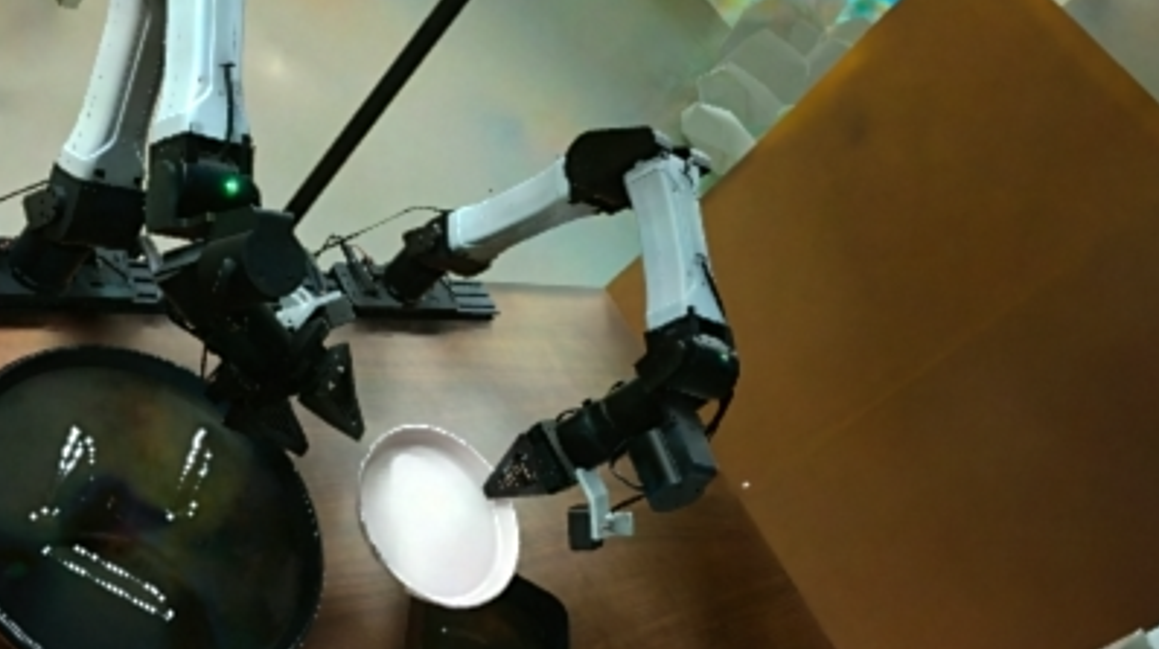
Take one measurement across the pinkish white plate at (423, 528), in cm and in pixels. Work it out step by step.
True span ≈ 18.5 cm
Edge pixels: (388, 430), (481, 602)
Span in pixels = √((481 − 388)² + (602 − 430)²) = 196 px
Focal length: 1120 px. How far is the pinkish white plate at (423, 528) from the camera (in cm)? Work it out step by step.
Depth = focal length × true span ÷ span in pixels = 1120 × 18.5 ÷ 196 = 105.7 cm
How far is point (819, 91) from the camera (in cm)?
166.1
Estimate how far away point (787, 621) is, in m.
1.570
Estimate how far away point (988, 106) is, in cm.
148.9
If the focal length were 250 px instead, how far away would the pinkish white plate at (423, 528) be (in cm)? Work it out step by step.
Depth = focal length × true span ÷ span in pixels = 250 × 18.5 ÷ 196 = 23.6 cm
